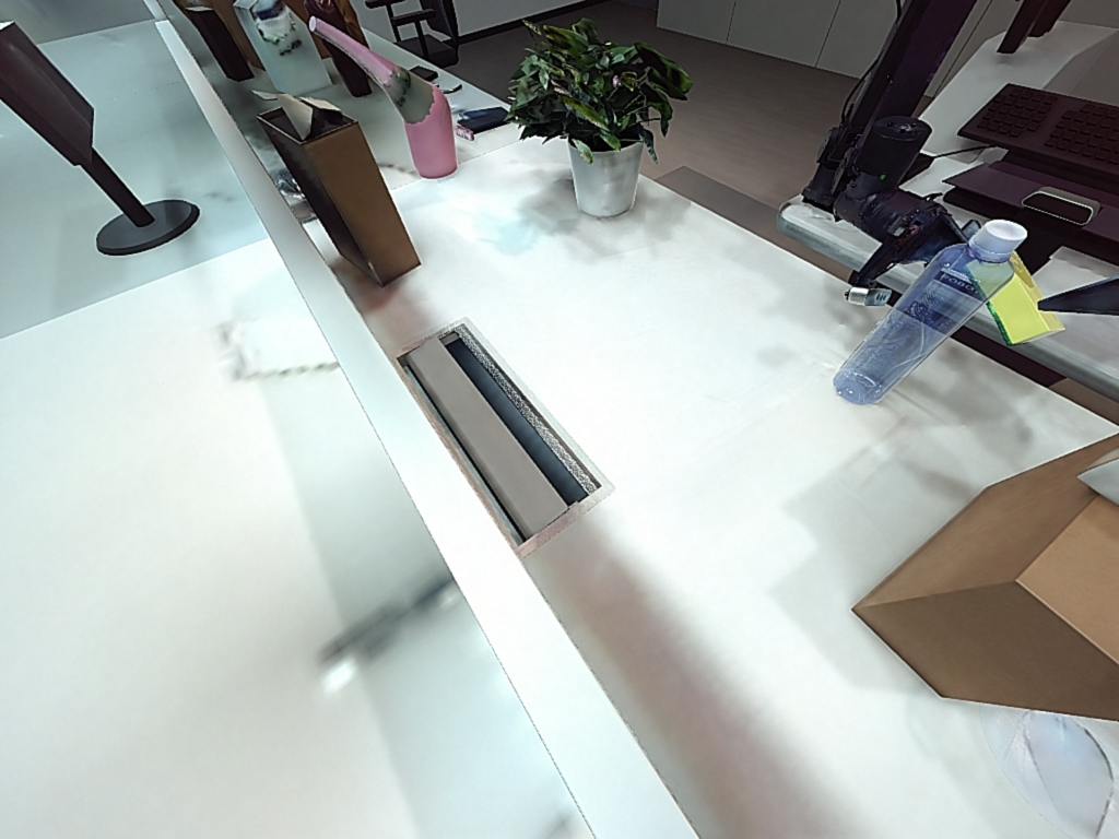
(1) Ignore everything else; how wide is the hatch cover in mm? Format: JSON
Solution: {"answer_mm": 62}
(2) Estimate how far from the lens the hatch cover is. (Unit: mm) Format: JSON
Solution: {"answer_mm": 607}
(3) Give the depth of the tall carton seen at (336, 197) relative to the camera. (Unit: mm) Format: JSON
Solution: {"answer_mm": 582}
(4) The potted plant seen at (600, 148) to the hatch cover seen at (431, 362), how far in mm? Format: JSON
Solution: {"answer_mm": 509}
